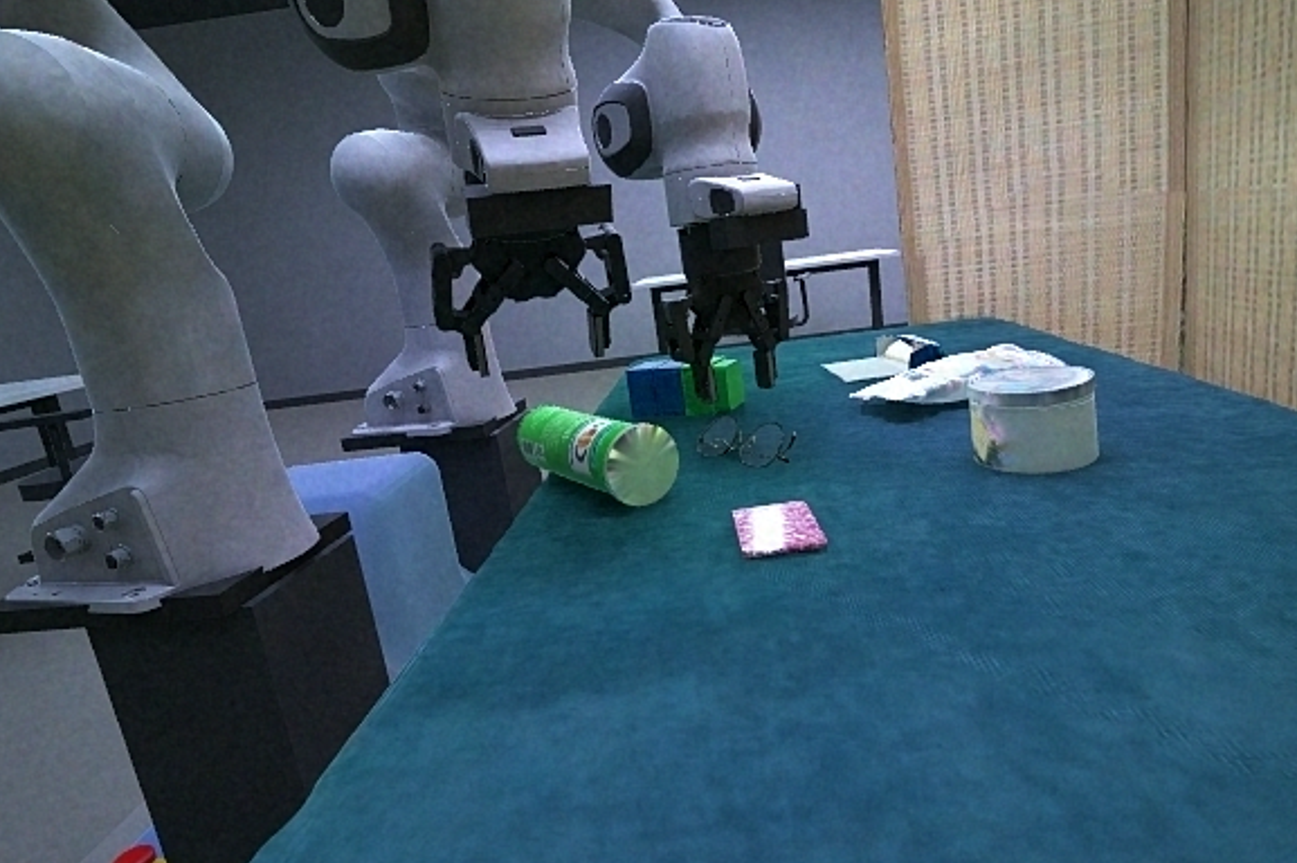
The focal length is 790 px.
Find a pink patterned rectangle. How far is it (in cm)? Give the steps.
Pixel: (792, 531)
Edge pixels: (737, 531), (813, 520)
Size in the image = sqrt((813 - 737)**2 + (531 - 520)**2) = 77 px
Physical size ~ 5.7 cm
Distance = focal length * physical size / size in the image = 790 * 5.7 / 77 = 58.5 cm
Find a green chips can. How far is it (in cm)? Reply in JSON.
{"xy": [585, 448], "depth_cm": 69.9}
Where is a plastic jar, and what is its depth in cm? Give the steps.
Pixel: (1064, 430)
Edge pixels: (1032, 407), (1037, 474)
Size in the image = sqrt((1037 - 1032)**2 + (474 - 407)**2) = 67 px
Physical size ~ 5.5 cm
Distance = focal length * physical size / size in the image = 790 * 5.5 / 67 = 64.9 cm
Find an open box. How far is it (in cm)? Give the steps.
Pixel: (931, 349)
Edge pixels: (831, 374), (931, 341)
Size in the image = sqrt((931 - 831)**2 + (374 - 341)**2) = 105 px
Physical size ~ 14.6 cm
Distance = focal length * physical size / size in the image = 790 * 14.6 / 105 = 109.8 cm
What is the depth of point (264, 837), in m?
0.635
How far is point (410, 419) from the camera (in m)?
1.082
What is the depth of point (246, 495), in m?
0.612
